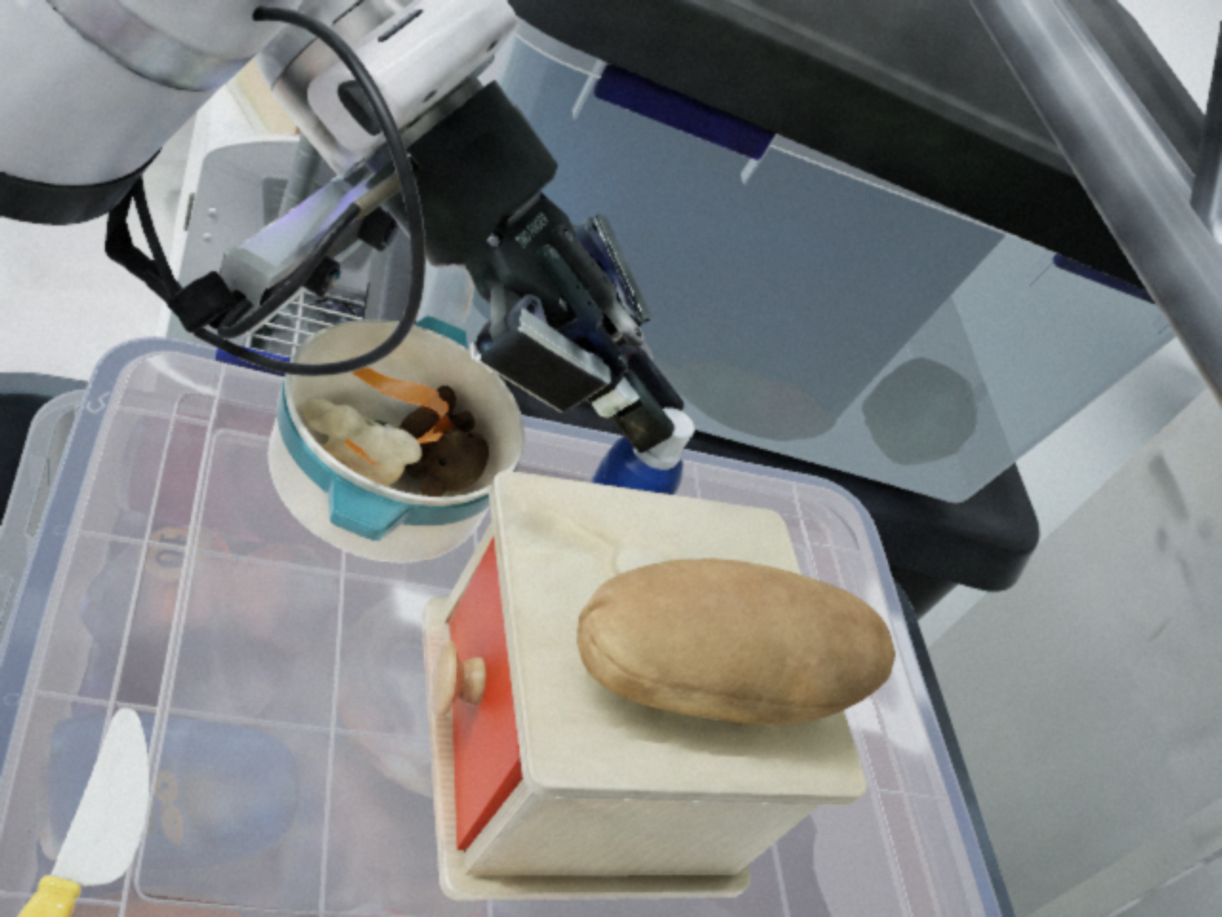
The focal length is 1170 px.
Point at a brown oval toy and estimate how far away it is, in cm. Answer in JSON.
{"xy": [747, 619], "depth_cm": 43.3}
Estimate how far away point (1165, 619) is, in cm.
142.7
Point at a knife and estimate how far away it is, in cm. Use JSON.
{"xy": [105, 839], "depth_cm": 44.8}
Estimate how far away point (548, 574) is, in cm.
48.6
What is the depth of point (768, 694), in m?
0.44
